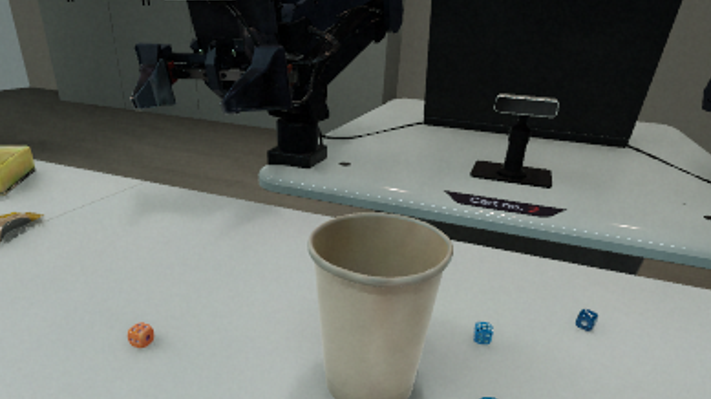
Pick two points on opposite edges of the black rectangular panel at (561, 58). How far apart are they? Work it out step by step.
Real span ≈ 37.9 cm
Edges: (428, 49), (657, 65)
Apparent span = √((657 − 428)² + (65 − 49)²) = 230 px
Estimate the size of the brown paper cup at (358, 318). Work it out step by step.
Real span ≈ 11.0 cm
Edges: (334, 398), (390, 214)
Apparent span = √((390 − 334)² + (398 − 214)²) = 192 px
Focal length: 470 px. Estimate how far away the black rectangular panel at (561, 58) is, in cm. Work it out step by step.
Distance from the camera = focal length × real span / apparent span = 470 × 37.9 / 230 = 77.4 cm
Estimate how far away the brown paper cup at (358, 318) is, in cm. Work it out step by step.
Distance from the camera = focal length × real span / apparent span = 470 × 11.0 / 192 = 26.9 cm
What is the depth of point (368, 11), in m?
0.739
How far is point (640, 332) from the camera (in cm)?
34.2
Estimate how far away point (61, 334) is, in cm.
31.2
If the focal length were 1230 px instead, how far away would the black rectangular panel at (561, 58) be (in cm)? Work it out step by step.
Distance from the camera = focal length × real span / apparent span = 1230 × 37.9 / 230 = 202.7 cm
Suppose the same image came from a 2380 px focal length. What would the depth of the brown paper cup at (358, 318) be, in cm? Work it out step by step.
Distance from the camera = focal length × real span / apparent span = 2380 × 11.0 / 192 = 136.4 cm
